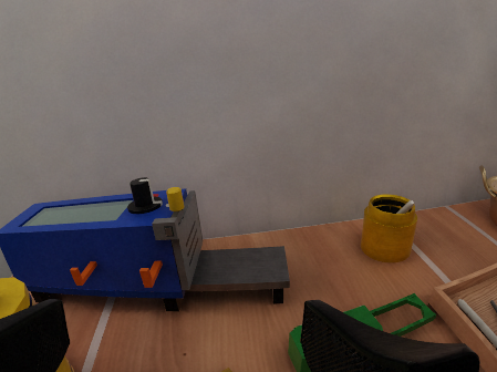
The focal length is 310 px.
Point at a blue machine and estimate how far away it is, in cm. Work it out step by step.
Pixel: (39, 247)
Edges: (139, 297), (147, 178)
Apparent size = sqrt((147 - 139)^2 + (297 - 178)^2) = 119 px
Real size ≈ 13.4 cm
Distance = focal length * real size / apparent size = 310 * 13.4 / 119 = 34.9 cm
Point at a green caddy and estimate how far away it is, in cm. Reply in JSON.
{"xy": [362, 317], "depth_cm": 24.5}
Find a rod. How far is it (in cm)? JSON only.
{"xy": [473, 314], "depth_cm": 22.7}
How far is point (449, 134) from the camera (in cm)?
41.9
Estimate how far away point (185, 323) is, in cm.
33.2
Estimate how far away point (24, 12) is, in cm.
34.4
